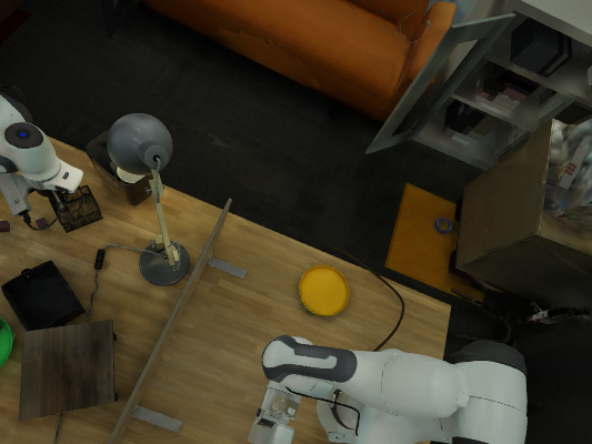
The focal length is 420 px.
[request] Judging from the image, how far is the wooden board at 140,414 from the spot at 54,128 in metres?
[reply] 1.69
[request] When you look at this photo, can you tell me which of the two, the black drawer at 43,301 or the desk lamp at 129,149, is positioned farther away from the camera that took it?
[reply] black drawer
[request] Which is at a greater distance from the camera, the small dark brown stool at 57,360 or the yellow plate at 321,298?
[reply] yellow plate
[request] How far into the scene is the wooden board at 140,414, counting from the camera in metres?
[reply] 1.15
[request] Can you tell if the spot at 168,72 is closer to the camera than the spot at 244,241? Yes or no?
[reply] No.
